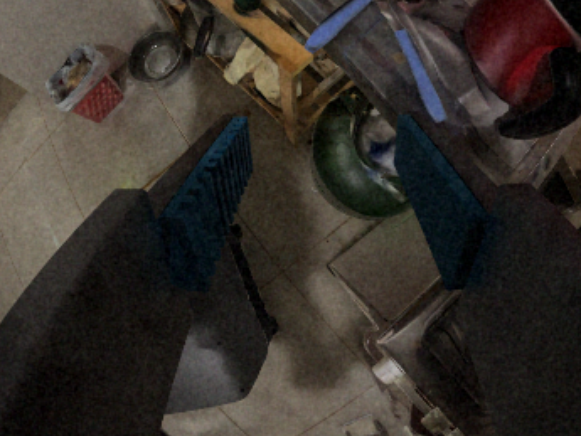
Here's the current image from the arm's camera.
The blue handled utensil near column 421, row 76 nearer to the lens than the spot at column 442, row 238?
No

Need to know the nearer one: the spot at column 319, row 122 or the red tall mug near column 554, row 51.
The red tall mug near column 554, row 51

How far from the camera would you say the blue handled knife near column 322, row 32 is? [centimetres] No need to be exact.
25 centimetres

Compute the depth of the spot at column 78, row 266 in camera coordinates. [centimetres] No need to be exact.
3 centimetres

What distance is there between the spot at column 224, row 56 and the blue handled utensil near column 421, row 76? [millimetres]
752 millimetres

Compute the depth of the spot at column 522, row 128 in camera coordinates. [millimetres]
200 millimetres

